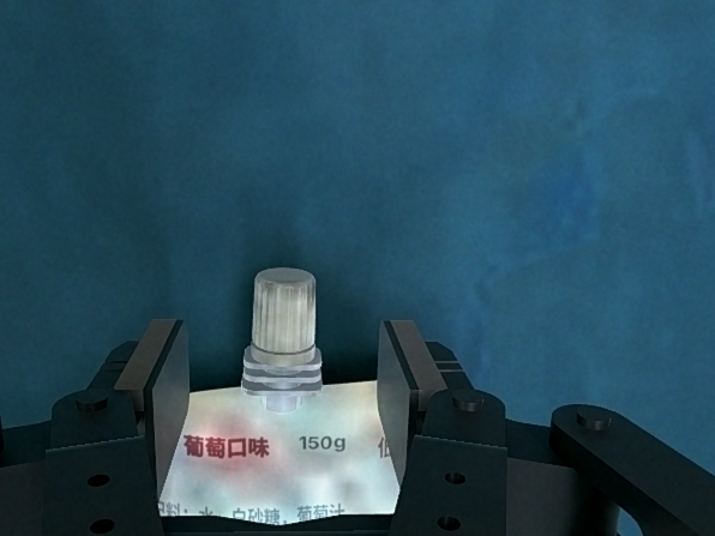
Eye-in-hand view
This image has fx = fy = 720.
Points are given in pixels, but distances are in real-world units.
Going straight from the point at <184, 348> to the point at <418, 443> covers 0.07 m.
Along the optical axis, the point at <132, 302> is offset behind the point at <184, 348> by 0.03 m.
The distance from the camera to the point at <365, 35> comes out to 0.17 m.
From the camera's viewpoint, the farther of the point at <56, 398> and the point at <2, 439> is the point at <56, 398>.
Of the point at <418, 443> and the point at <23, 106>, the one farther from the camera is the point at <23, 106>.
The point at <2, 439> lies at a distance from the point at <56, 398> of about 0.08 m.
